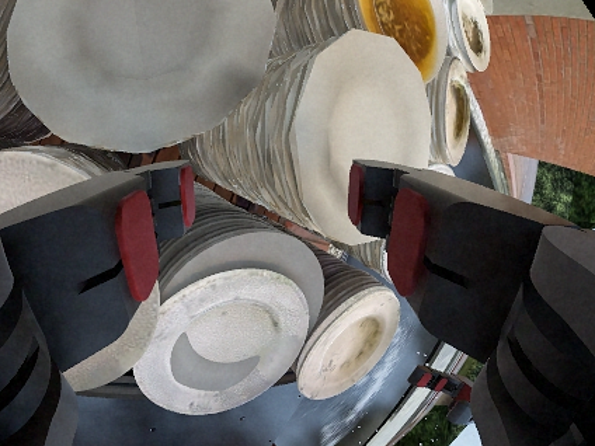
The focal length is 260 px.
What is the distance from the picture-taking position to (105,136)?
5.76 inches

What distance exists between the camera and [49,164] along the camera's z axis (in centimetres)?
11.1

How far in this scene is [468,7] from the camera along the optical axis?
1.292 feet

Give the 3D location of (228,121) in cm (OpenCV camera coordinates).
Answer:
(-8.1, -12.1, 28.7)

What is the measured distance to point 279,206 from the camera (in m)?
0.283

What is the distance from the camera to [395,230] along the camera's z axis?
9.2cm

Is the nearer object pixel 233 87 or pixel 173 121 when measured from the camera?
pixel 173 121

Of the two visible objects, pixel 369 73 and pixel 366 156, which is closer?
pixel 369 73

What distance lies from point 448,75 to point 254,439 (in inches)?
35.01

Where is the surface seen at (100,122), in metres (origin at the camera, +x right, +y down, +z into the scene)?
(-0.140, -0.074, 0.141)

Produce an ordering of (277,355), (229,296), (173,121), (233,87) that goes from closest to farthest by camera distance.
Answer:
1. (173,121)
2. (233,87)
3. (229,296)
4. (277,355)

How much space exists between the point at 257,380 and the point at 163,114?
1.145 ft

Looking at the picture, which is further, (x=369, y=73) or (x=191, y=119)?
(x=369, y=73)

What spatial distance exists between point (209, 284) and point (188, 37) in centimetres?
22.7

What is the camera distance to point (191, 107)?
184 mm

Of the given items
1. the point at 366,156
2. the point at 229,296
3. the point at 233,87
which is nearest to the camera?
the point at 233,87

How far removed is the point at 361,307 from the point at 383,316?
0.312ft

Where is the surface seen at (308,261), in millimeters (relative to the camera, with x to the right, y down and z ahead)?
(13, 47, 318)

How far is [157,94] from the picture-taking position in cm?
16.8

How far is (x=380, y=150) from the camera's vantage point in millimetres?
294

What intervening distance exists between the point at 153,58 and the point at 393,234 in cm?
21.8

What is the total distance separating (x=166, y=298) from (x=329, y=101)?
0.759ft

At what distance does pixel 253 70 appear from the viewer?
0.204 meters
